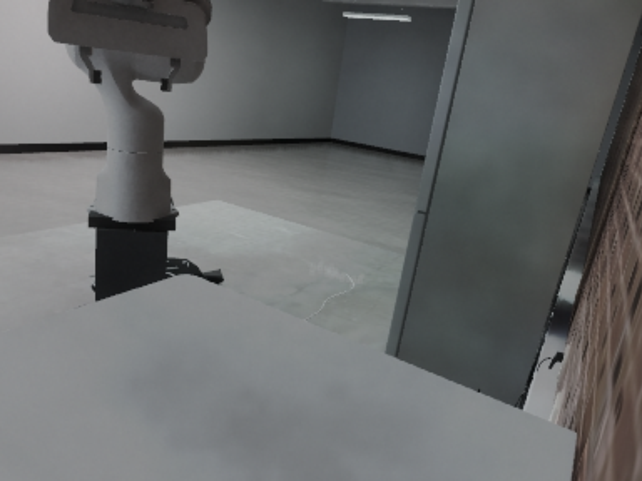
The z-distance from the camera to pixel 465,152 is 1.75 m.
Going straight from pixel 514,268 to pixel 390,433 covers 1.39 m.
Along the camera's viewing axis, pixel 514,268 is 1.74 m out.
